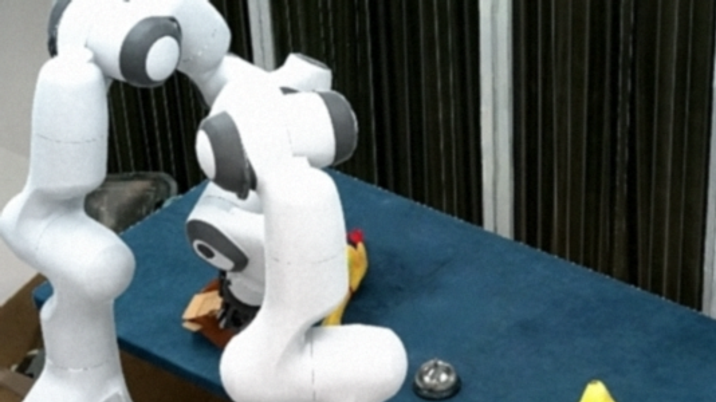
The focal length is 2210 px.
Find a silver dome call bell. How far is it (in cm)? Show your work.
Position in the image: (437, 379)
Opposite edges: (420, 367), (451, 397)
Apparent span = √((451 − 420)² + (397 − 367)²) = 43 px
Real span ≈ 7.0 cm
Depth = focal length × real span / apparent span = 2210 × 7.0 / 43 = 359.8 cm
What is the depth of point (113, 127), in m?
4.699
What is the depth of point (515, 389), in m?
3.564
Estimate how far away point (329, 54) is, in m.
4.253
